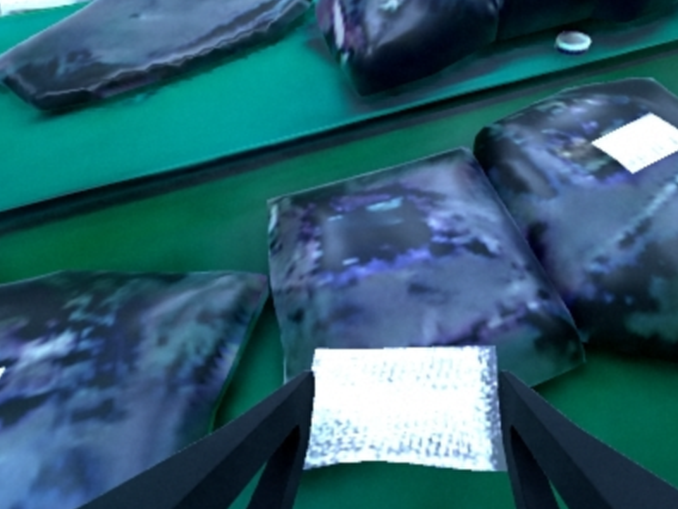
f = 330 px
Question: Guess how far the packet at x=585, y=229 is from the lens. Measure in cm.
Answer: 15.6 centimetres.

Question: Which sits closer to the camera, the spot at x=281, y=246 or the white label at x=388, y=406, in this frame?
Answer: The white label at x=388, y=406.

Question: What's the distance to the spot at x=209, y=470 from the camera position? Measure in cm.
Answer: 6.3 centimetres.

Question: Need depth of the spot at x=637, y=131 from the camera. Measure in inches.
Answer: 6.7 inches.

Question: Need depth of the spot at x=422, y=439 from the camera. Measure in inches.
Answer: 3.8 inches.

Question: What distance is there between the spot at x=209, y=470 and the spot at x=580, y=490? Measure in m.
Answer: 0.060 metres.

